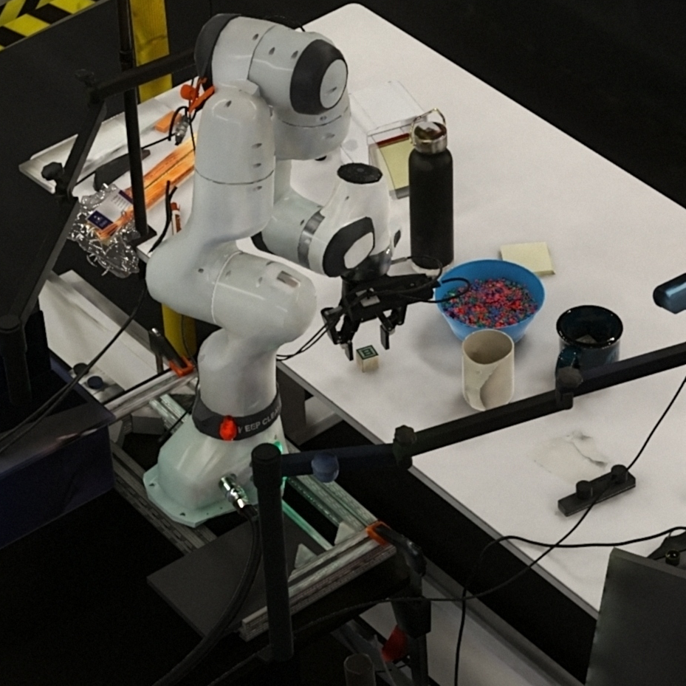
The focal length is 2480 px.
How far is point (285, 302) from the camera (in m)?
3.404
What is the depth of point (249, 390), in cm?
353.8
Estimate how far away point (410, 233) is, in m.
4.091
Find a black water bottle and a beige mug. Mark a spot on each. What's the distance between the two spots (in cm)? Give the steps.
Black water bottle: at (438, 184), depth ≈ 399.2 cm
Beige mug: at (484, 349), depth ≈ 386.3 cm
Offset in the image plane ≈ 27.1 cm
Depth offset = 399.2 − 386.3 = 12.9 cm
Distance = √(offset in the image plane² + depth offset²) = √(27.1² + 12.9²) = 30.0 cm
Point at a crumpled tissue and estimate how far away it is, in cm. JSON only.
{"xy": [574, 471], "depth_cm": 373.4}
